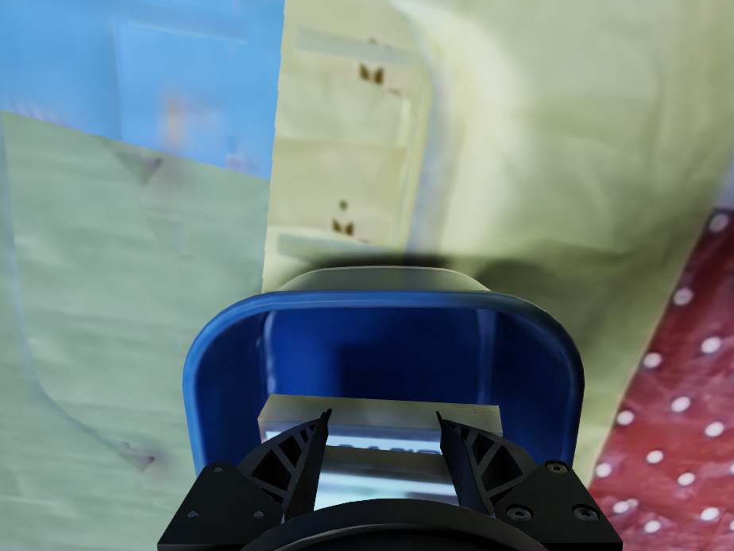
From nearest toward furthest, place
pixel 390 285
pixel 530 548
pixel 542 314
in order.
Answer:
pixel 530 548, pixel 542 314, pixel 390 285

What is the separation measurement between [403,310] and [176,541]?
0.539 feet

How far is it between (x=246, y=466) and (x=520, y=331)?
0.141m

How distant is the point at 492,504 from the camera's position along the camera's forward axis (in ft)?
0.412

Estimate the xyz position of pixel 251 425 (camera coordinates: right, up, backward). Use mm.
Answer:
(-61, -79, -259)

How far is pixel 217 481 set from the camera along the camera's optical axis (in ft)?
0.407

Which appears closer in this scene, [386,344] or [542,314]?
[542,314]

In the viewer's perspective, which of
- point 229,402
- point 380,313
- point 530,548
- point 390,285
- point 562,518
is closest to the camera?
point 530,548

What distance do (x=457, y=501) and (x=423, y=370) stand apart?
9.2 cm

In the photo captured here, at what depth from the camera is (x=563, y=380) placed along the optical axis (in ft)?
0.667

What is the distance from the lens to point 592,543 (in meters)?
0.101

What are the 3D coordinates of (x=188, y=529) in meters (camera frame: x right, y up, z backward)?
(-0.038, -0.055, -0.107)

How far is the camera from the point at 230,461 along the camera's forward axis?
0.241 meters

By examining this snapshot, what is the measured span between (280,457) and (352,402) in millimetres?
55

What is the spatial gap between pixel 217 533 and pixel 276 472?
4.5cm

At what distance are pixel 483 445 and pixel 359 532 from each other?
9.7 cm

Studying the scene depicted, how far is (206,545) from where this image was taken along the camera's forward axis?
0.102 meters

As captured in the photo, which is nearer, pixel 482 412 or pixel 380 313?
pixel 482 412

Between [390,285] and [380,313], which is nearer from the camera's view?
[390,285]

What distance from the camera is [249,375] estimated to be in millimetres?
249

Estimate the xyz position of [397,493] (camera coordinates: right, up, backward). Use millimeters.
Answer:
(11, -81, -182)

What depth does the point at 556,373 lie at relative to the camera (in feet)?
0.683

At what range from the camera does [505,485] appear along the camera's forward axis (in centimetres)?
13.3
